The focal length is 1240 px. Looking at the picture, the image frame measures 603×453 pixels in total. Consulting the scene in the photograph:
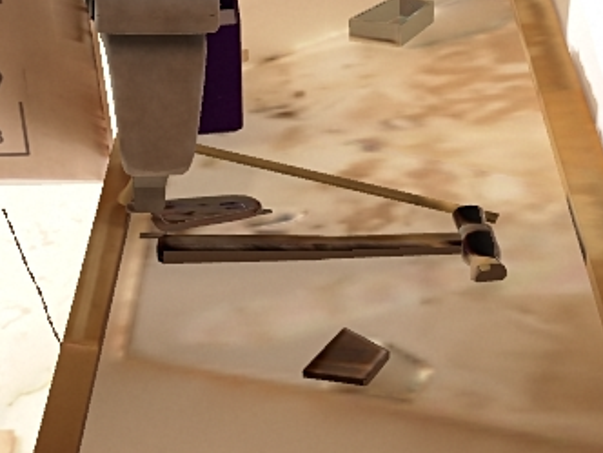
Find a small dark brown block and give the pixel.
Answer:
[345, 364]

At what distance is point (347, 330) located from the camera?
801mm

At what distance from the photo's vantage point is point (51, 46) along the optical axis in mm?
1079

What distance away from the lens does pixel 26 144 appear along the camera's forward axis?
1140 mm

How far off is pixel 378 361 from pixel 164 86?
0.24m

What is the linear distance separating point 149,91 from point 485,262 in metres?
0.30

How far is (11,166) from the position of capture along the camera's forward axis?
1.15 metres

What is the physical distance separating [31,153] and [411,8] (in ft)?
1.24

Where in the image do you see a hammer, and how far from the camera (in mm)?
(471, 230), 869 mm

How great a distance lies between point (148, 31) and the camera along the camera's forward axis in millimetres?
628

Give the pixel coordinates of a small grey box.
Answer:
(405, 20)

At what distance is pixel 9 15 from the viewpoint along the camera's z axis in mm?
1063

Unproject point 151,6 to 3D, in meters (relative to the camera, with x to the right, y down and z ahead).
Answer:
(-0.075, -0.110, 0.621)

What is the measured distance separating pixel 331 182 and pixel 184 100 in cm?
31.7

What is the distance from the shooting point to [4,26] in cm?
106.9

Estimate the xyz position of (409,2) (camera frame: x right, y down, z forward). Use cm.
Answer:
(10.1, -21.0, 115.8)

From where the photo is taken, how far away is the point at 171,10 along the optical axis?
623 mm

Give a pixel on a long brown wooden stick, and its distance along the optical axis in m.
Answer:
(253,161), 0.972 m
